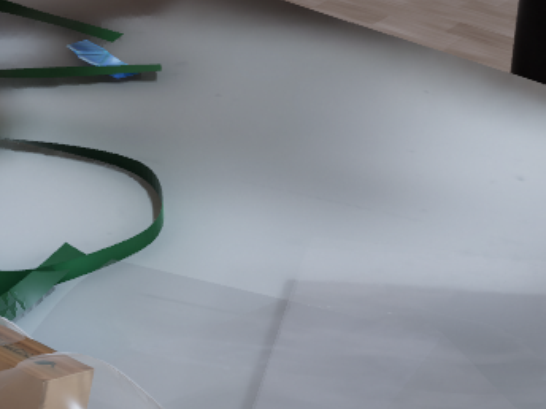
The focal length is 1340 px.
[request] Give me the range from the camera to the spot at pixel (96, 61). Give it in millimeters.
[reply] I'd say 631mm.
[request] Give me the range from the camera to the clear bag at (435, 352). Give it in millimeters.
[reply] I'd say 413mm.
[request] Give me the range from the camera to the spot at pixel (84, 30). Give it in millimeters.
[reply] I'd say 664mm.
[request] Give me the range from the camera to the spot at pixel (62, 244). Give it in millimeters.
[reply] I'd say 484mm.
